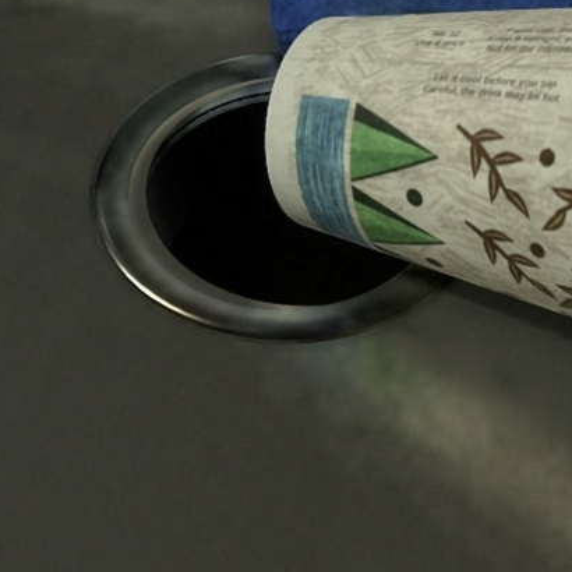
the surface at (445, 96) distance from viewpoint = 36.8 cm
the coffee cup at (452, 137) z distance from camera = 36.5 cm
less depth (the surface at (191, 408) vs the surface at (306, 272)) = the surface at (191, 408)
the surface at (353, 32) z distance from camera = 39.8 cm
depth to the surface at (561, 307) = 37.2 cm
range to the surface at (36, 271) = 41.8 cm
